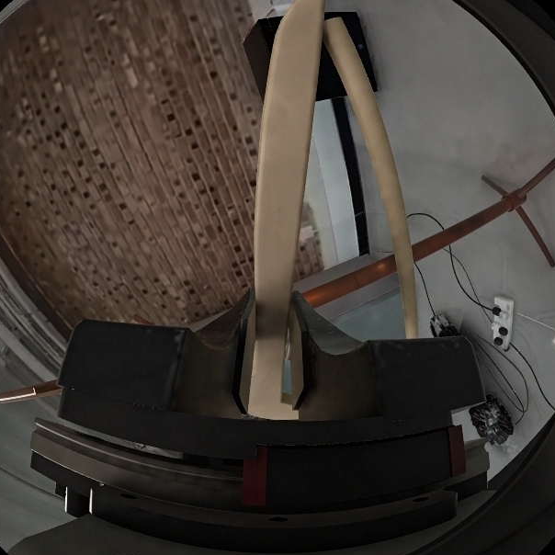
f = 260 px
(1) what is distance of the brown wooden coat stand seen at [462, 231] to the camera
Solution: Around 439 millimetres
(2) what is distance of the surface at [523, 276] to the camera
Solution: Around 638 millimetres
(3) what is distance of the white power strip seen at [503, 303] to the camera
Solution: Around 745 millimetres
